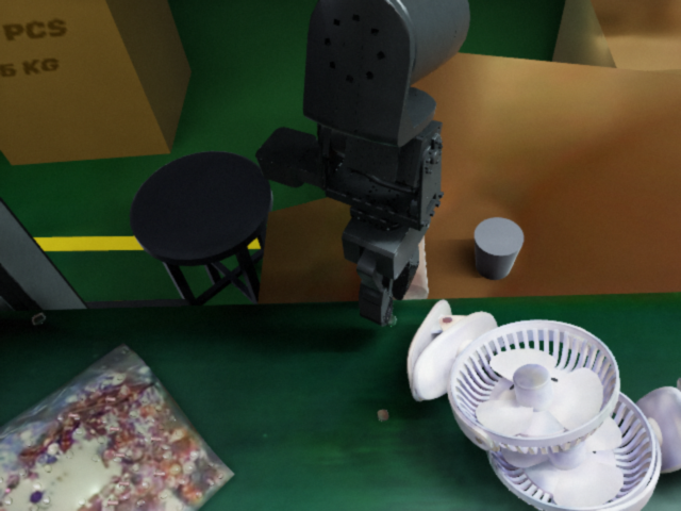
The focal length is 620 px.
In the real scene, the grey tapered cylinder at (500, 236) and the point at (652, 373) are separated by 11.4 inches, point to point.
In the real scene, the point at (16, 67) and the point at (331, 437) are separated by 63.5 inches, point to point.
In the real scene, the point at (451, 402) and the point at (435, 73) are separated by 32.7 inches, point to point.
In the real scene, the point at (564, 325) and the point at (654, 300) are separated by 7.2 inches, point to point.
The distance from the camera to the grey tapered cylinder at (500, 236) comes out to 34.8 inches.
